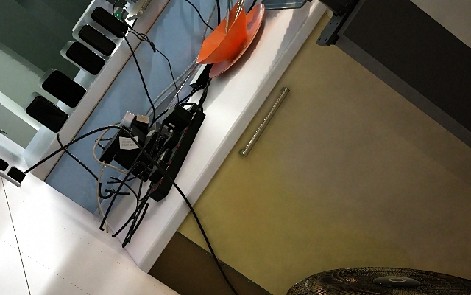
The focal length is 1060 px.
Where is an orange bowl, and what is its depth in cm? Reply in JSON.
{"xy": [224, 44], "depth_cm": 269.3}
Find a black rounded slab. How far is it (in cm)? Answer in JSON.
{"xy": [45, 115], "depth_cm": 291.4}
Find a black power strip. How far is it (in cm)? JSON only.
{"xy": [188, 119], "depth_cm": 264.5}
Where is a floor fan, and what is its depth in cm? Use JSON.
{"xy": [335, 281], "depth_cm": 225.0}
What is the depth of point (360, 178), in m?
2.503
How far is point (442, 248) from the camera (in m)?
2.563
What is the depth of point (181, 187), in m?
2.479
